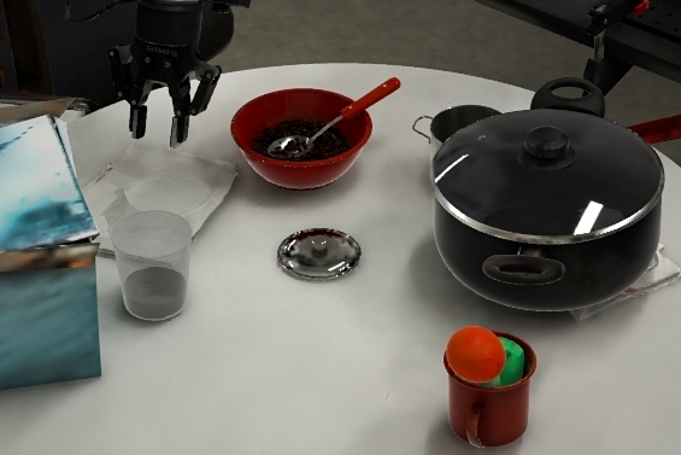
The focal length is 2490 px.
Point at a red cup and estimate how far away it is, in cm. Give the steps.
Location: (498, 424)
Edges: (448, 391), (530, 386)
Span in pixels = sqrt((530 - 448)**2 + (391 - 386)**2) = 82 px
Actual span ~ 8.0 cm
Distance = focal length * actual span / span in pixels = 2490 * 8.0 / 82 = 242.9 cm
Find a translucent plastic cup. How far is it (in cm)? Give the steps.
Location: (154, 263)
Edges: (151, 210), (151, 319)
Span in pixels = 319 - 210 = 109 px
Actual span ~ 11.7 cm
Distance = focal length * actual span / span in pixels = 2490 * 11.7 / 109 = 267.3 cm
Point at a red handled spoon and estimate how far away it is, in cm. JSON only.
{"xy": [379, 95], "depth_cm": 287.5}
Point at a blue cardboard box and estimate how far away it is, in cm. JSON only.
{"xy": [12, 169], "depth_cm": 260.2}
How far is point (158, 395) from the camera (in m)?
2.558
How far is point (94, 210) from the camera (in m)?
2.819
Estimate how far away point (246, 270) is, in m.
2.728
